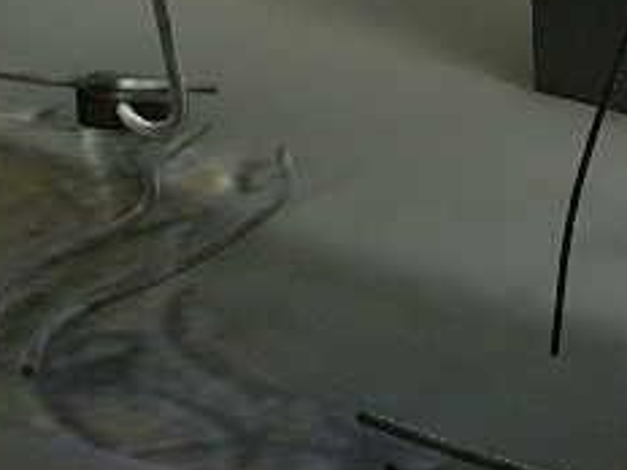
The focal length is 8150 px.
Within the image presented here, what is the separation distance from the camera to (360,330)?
482.4cm

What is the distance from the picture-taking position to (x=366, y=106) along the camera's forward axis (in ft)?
16.91

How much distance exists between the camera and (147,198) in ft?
16.43

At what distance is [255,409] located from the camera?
472.5cm

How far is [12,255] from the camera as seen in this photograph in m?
4.95

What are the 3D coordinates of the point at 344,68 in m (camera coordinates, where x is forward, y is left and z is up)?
(5.217, -0.020, 0.106)

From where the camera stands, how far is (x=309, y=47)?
525.5 centimetres

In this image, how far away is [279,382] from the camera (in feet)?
15.61

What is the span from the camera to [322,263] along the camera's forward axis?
4922mm

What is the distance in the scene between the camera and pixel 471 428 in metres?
4.69

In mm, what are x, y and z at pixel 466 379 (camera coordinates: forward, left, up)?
(4751, -89, -84)
